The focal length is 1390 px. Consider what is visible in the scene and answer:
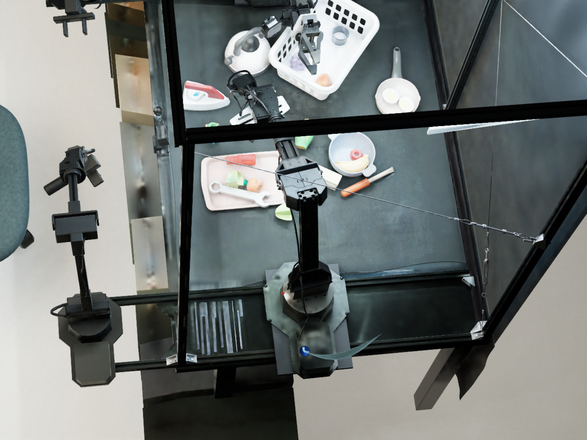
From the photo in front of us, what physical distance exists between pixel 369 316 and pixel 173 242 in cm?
52.3

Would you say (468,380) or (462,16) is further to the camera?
(468,380)

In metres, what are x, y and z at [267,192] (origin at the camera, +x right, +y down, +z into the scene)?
(-0.066, -0.071, 3.534)

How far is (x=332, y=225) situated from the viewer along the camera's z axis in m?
3.529

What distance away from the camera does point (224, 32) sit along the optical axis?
12.196 ft

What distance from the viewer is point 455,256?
11.556ft

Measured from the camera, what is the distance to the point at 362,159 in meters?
3.568

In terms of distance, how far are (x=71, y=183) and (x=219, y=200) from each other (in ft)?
1.503

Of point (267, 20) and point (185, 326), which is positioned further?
point (267, 20)

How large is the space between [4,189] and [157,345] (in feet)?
1.952

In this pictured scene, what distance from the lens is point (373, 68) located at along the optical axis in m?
3.710

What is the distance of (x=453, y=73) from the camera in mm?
3599

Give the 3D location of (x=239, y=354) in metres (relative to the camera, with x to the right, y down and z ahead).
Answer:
(-0.130, 0.327, 3.363)

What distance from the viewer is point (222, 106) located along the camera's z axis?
3626 mm

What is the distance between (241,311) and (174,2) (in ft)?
2.920

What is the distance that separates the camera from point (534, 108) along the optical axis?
2.240 meters

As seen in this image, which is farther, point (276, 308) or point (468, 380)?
point (468, 380)
